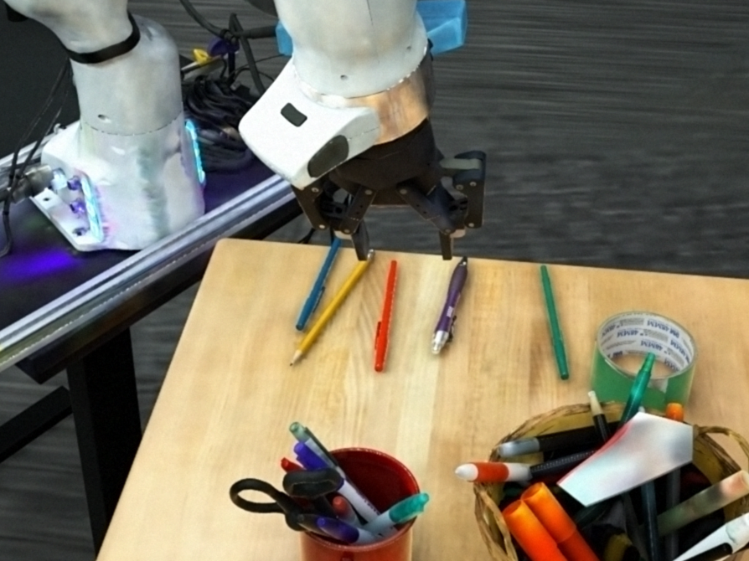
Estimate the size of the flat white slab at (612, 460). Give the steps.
True size ≈ 9.4 cm
Edge pixels: (558, 485), (691, 425)
Size in pixels = √((691 - 558)² + (485 - 425)²) = 146 px
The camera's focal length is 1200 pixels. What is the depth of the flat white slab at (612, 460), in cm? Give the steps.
Distance = focal length × true size / size in pixels = 1200 × 9.4 / 146 = 77.3 cm
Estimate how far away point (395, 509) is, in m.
0.811
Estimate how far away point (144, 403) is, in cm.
242.0
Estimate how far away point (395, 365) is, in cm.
106.1
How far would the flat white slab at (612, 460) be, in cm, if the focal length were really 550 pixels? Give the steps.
Distance = focal length × true size / size in pixels = 550 × 9.4 / 146 = 35.4 cm
